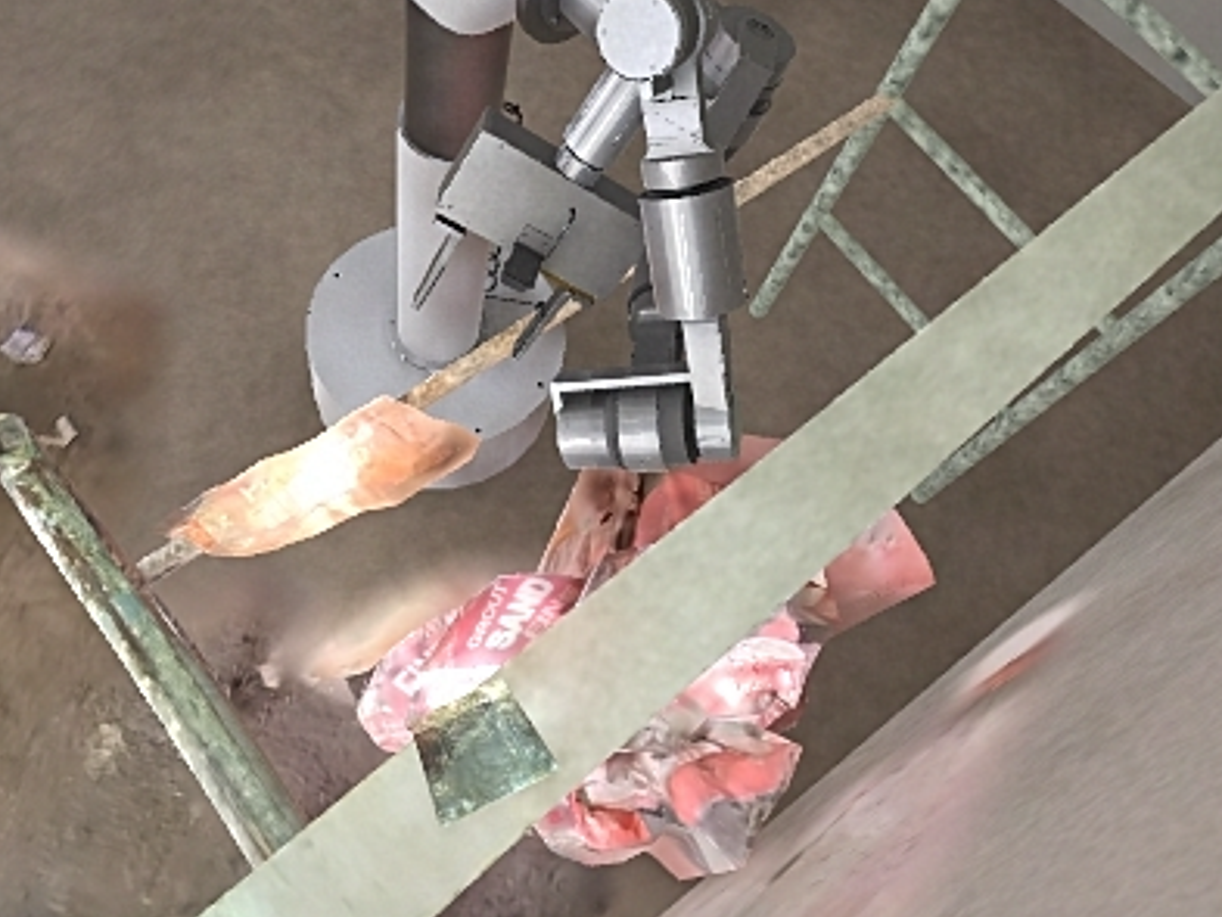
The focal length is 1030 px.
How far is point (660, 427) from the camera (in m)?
0.829
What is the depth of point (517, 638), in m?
1.658
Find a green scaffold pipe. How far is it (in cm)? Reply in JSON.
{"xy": [138, 635], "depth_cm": 86.5}
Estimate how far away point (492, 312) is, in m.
2.085
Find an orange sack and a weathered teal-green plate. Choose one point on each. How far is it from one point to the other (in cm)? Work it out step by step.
Orange sack: at (365, 458), depth: about 137.8 cm
Weathered teal-green plate: at (508, 750), depth: about 83.2 cm
Offset in the image plane: about 33.3 cm
Depth offset = 137.8 - 83.2 = 54.6 cm
Straight-line distance = sqrt(offset in the image plane^2 + depth offset^2) = sqrt(33.3^2 + 54.6^2) = 64.0 cm
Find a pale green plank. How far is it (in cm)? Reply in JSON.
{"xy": [629, 666], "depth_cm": 87.9}
